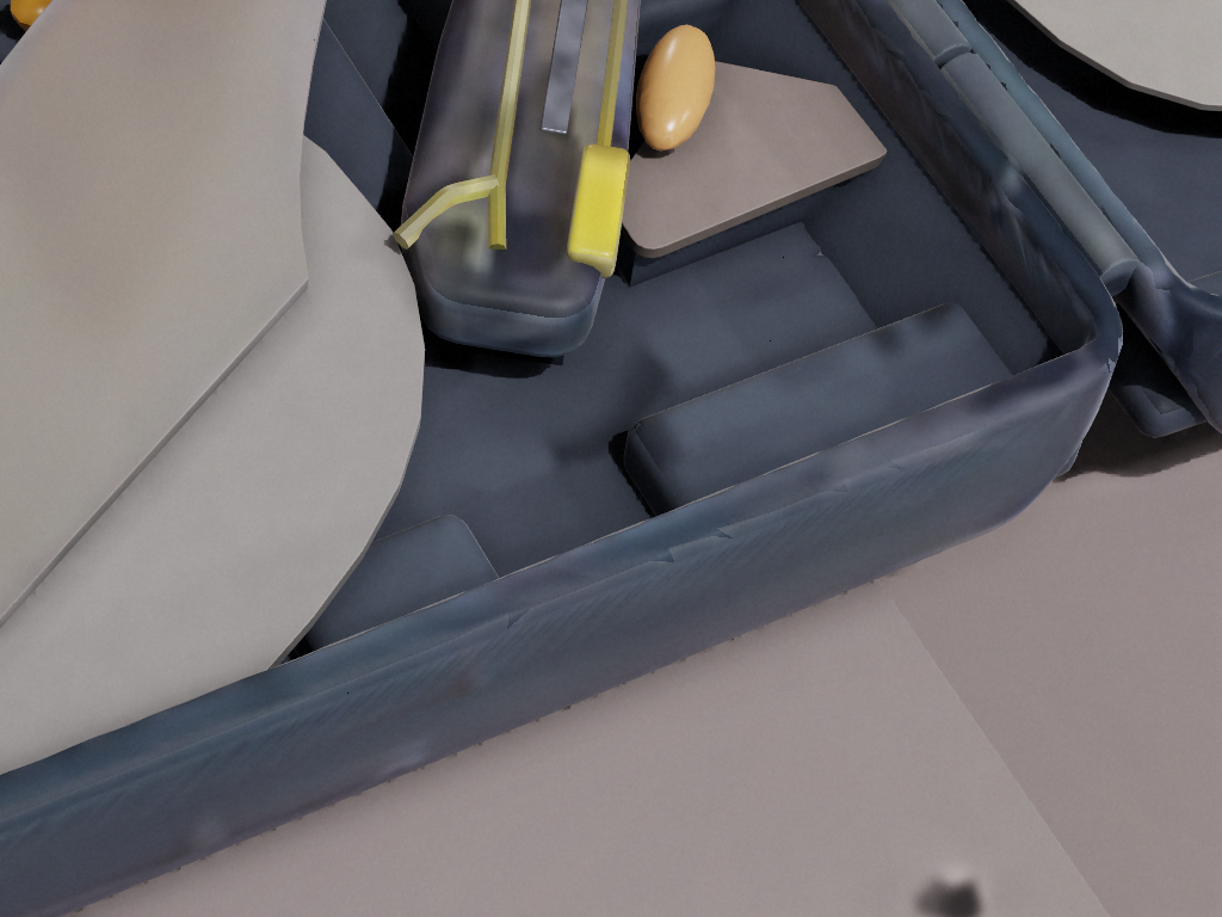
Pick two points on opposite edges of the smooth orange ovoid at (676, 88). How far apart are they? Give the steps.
Physical size ~ 1.4 cm
Edge pixels: (639, 76), (709, 99)
Size in the image = sqrt((709 - 639)**2 + (99 - 76)**2) = 74 px
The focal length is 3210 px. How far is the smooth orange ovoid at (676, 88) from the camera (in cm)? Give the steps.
Depth = focal length * physical size / size in the image = 3210 * 1.4 / 74 = 60.7 cm
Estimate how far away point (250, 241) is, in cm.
56.2
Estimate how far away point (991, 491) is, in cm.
56.2
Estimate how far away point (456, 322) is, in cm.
56.2
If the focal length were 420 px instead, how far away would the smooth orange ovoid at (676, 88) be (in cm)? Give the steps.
Depth = focal length * physical size / size in the image = 420 * 1.4 / 74 = 7.9 cm
